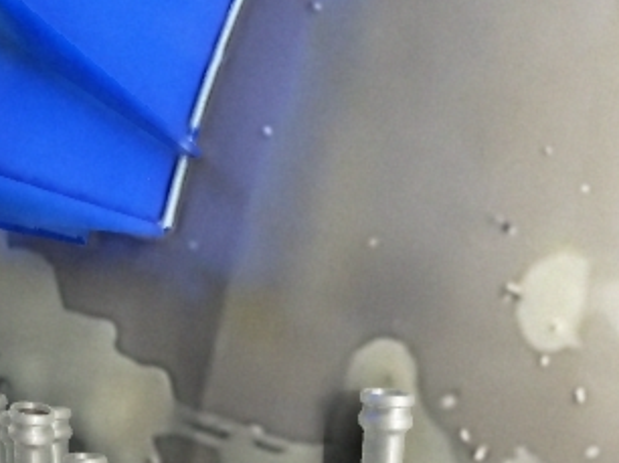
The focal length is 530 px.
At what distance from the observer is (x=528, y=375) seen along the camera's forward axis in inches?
5.43

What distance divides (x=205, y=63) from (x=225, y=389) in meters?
0.101

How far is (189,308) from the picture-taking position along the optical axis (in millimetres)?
159

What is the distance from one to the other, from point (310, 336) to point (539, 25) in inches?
4.89

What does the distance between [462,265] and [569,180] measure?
4.3 centimetres

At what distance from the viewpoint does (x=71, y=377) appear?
16.2 cm

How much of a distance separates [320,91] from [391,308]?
7.0 cm

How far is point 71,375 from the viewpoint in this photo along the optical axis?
0.163 metres

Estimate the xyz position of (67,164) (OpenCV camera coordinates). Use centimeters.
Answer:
(-5.3, -1.5, 10.7)

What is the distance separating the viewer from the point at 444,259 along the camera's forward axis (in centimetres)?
14.8

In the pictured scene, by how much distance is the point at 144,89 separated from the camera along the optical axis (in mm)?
131

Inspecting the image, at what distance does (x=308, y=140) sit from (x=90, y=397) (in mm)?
109

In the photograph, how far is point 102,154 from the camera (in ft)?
0.392

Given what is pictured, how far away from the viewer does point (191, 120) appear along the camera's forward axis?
16.3 centimetres

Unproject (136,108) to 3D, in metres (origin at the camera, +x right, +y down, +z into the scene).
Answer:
(-0.041, -0.028, 0.117)

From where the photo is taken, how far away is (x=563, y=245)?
14.2cm

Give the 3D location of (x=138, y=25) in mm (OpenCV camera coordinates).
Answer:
(-43, -50, 119)

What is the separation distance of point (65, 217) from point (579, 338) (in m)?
0.139
